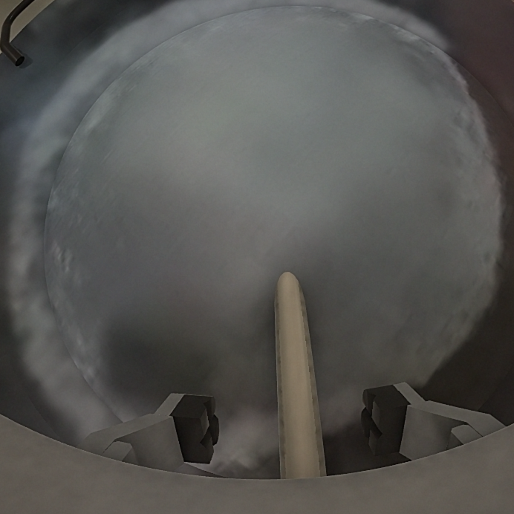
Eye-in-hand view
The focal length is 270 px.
Would moving the gripper 5 cm in its pointing direction leave it still before the spot at pixel (446, 216)? (yes/no)
Answer: no
How far is the spot at pixel (352, 80) displaced sideways from the gripper fingers?
Answer: right: 3.8 cm
To get the spot at pixel (352, 80) straight ahead of the gripper, up or down in its camera view?
Answer: up
Give me the in-plane correction for aiming the gripper at the spot at pixel (232, 134).
Answer: left: 2.8 cm, then up: 11.5 cm
What move in the plane normal to the approach direction makes the tool tip face the spot at pixel (446, 216) head-on?
Answer: right: 7.5 cm, then up: 7.2 cm
How much further along its pointing direction must the tool tip go to reach the level of the spot at pixel (352, 80)?
Answer: roughly 4.8 cm
